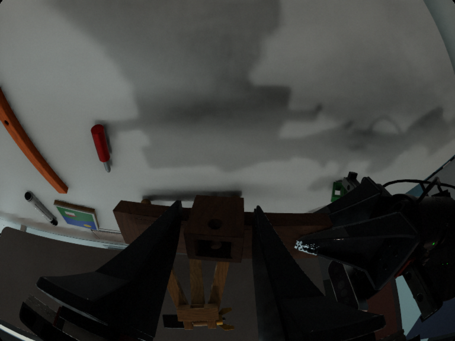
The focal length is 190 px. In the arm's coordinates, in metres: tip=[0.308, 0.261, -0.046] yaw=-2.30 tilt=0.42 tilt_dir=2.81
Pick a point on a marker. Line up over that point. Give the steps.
Marker: at (45, 215)
Spot straight below the gripper: (217, 204)
Offset right in the image ~ -0.354 m
Offset up in the image ~ -0.165 m
Image right, in the arm's axes = (cos(yaw), sin(yaw)) = (cos(-2.30), sin(-2.30)) = (-0.666, -0.746)
Image up, in the arm's axes = (-sin(yaw), cos(yaw)) = (0.746, -0.666)
Move = offset right * image right + offset up * image up = -0.354 * (-0.666, -0.746) + (-0.165) * (0.746, -0.666) = (0.113, 0.374) m
Target = tip + move = (0.308, 0.261) + (0.113, 0.374) = (0.421, 0.635) m
Length of the move = sqrt(0.113**2 + 0.374**2) = 0.391 m
Lined up to begin with (within 0.02 m)? 0.391 >= 0.02, so no
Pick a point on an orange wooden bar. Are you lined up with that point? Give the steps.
Orange wooden bar: at (55, 182)
Spot straight below the gripper: (217, 204)
Offset right in the image ~ -0.210 m
Offset up in the image ~ -0.056 m, after correcting for the viewing angle (in raw pixels, the point is above the landing spot)
Image right, in the arm's axes = (cos(yaw), sin(yaw)) = (cos(-2.30), sin(-2.30)) = (-0.666, -0.746)
Image up, in the arm's axes = (-sin(yaw), cos(yaw)) = (0.746, -0.666)
Move = offset right * image right + offset up * image up = -0.210 * (-0.666, -0.746) + (-0.056) * (0.746, -0.666) = (0.098, 0.194) m
Target = tip + move = (0.308, 0.261) + (0.098, 0.194) = (0.406, 0.455) m
Length of the move = sqrt(0.098**2 + 0.194**2) = 0.217 m
Lined up (within 0.02 m)? 0.217 >= 0.02, so no
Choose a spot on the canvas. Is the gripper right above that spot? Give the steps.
Canvas: at (76, 216)
Spot straight below the gripper: (217, 204)
Offset right in the image ~ -0.265 m
Offset up in the image ~ -0.172 m
Image right, in the arm's axes = (cos(yaw), sin(yaw)) = (cos(-2.30), sin(-2.30)) = (-0.666, -0.746)
Image up, in the arm's axes = (-sin(yaw), cos(yaw)) = (0.746, -0.666)
Move = offset right * image right + offset up * image up = -0.265 * (-0.666, -0.746) + (-0.172) * (0.746, -0.666) = (0.048, 0.312) m
Target = tip + move = (0.308, 0.261) + (0.048, 0.312) = (0.356, 0.573) m
Length of the move = sqrt(0.048**2 + 0.312**2) = 0.316 m
Lined up (within 0.02 m)? 0.316 >= 0.02, so no
